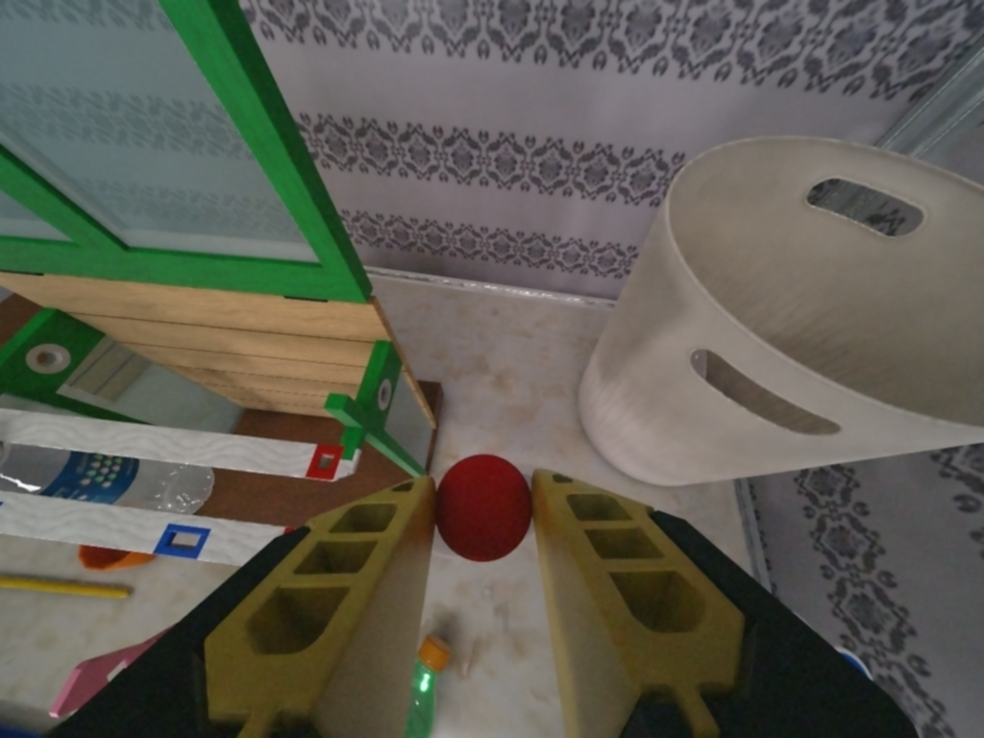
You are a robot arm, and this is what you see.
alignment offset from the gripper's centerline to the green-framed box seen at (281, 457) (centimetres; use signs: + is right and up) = -13, -6
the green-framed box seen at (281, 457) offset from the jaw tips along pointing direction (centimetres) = 8
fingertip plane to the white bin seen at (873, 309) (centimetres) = 21
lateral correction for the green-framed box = left
